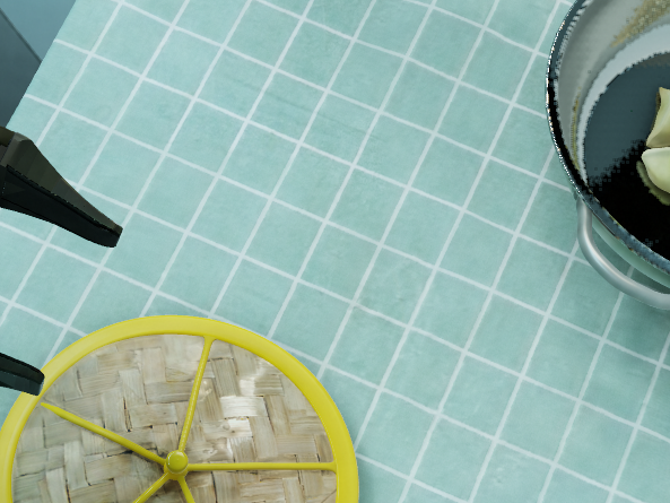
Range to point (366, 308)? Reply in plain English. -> Point (366, 308) has a depth from the camera of 1113 millimetres.
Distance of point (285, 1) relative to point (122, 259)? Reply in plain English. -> Taking depth into account, point (122, 259) and point (285, 1) are 232 millimetres apart.
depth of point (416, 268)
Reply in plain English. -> Point (416, 268) sits 1130 millimetres from the camera.
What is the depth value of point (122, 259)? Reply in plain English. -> In this image, the depth of point (122, 259) is roughly 1111 millimetres.
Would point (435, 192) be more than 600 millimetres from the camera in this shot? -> Yep
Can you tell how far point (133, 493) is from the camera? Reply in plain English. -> Relative to the camera, point (133, 493) sits at a depth of 1004 millimetres.
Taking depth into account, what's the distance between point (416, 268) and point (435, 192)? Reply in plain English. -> Measured in 3D, the distance from point (416, 268) to point (435, 192) is 58 millimetres.
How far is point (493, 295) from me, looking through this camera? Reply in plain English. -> In this image, the depth of point (493, 295) is roughly 1124 millimetres.
